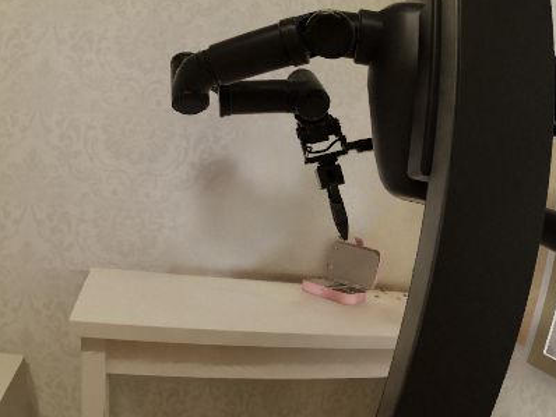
The pink jewelry box at pixel (356, 278) has a depth from the camera of 44.6 in.
From the viewpoint of this photo, the point at (349, 247) is 45.6 in away.
The point at (401, 89) and the pink jewelry box at pixel (356, 278) sit about 24.6 in from each other.
The range from the camera to the point at (21, 393) is 34.4 in.
The depth of the point at (468, 400) is 18.8 in.
Depth comparison of the point at (443, 308) and the point at (87, 360): the farther is the point at (87, 360).
The distance from the point at (468, 400) to the point at (349, 247) is 27.4 in.
Along the camera's viewing axis, the point at (541, 141) is 18.4 in out.
